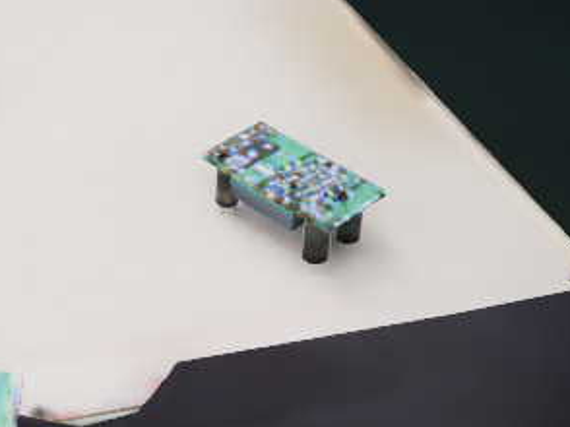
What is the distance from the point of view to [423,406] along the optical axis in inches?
17.23

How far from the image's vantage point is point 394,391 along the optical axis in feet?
1.450

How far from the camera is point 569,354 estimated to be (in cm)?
46.3

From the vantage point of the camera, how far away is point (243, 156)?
534mm

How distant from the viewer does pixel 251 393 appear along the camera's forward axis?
43.5 cm

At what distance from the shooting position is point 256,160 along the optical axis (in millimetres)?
533

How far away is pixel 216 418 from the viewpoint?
42.5cm

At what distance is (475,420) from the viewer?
43.5cm

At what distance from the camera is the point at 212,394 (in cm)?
43.3
